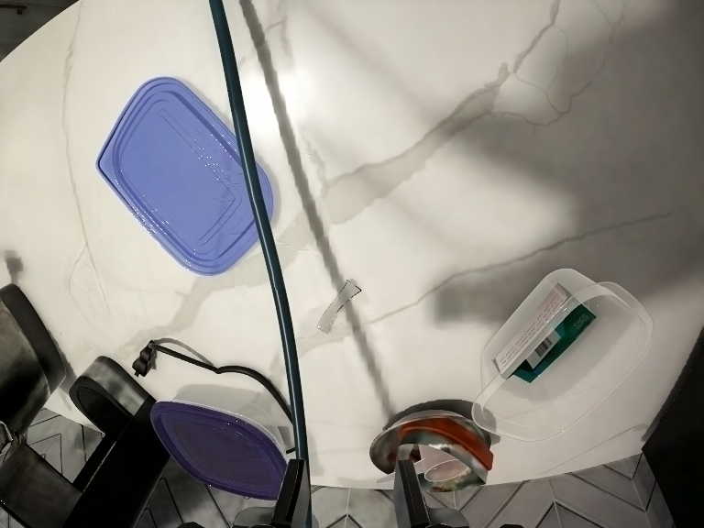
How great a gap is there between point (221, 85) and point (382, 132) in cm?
12.3

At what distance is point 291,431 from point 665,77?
0.520 metres

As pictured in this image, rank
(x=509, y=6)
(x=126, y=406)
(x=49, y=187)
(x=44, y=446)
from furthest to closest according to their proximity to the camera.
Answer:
(x=44, y=446)
(x=126, y=406)
(x=49, y=187)
(x=509, y=6)

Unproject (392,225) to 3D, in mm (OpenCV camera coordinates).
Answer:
(30, -28, 244)

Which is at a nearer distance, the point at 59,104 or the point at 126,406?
the point at 59,104

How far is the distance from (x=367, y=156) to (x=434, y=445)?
0.855 feet

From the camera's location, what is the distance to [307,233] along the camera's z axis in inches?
10.00

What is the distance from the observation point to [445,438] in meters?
0.289

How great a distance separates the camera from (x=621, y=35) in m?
0.155

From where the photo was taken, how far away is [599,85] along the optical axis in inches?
6.99

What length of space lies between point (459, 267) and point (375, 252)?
0.067 meters

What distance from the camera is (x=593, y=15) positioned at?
0.506 ft

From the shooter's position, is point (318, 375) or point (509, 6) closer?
point (509, 6)

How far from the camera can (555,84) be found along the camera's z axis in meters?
0.185

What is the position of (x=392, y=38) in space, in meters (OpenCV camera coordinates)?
(0.027, -0.149, 0.187)

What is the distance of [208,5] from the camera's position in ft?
0.601

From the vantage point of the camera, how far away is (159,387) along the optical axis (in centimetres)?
36.4
